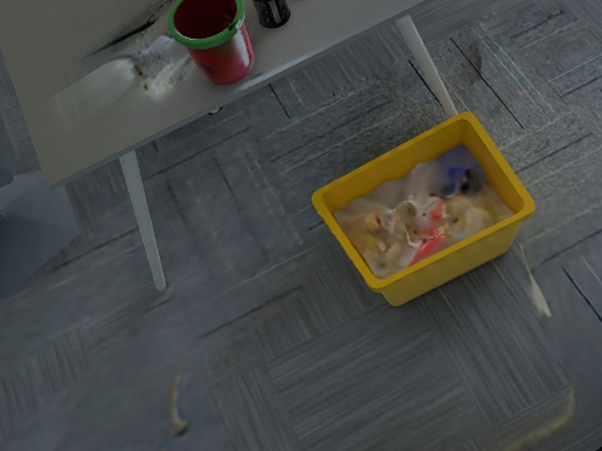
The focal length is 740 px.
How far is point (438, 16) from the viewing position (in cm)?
283.4

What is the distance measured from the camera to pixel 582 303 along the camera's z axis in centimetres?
219.5

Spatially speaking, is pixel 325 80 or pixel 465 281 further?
pixel 325 80

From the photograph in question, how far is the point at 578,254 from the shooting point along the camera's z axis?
2270mm

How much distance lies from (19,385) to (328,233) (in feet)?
3.670

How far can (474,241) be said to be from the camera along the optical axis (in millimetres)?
2061

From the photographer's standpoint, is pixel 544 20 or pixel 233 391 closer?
pixel 233 391

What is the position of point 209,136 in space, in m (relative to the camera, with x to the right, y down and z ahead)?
(-0.339, -0.333, 2.787)

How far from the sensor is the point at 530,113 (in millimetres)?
2545

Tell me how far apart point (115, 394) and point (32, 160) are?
3.422 feet

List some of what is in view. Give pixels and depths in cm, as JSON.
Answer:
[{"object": "black mesh pen holder", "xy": [273, 15], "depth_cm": 190.8}, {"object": "yellow storage crate", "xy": [486, 240], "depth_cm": 212.9}]

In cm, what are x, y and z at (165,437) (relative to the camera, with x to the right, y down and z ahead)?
(-40.9, 64.3, 227.9)

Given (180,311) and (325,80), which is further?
(325,80)

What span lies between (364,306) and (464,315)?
31.4 centimetres

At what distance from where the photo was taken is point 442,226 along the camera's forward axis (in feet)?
7.360

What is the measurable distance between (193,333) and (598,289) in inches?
50.41

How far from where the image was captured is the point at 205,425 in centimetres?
227.0

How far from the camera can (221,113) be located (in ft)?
9.272
